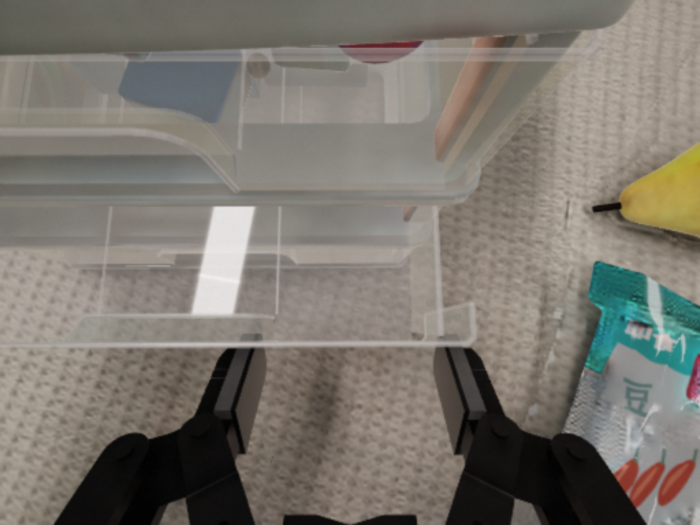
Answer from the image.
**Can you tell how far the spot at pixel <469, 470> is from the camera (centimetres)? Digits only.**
9.2

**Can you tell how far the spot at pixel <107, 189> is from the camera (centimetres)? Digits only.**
10.2

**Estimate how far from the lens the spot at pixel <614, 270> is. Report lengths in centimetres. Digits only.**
19.3

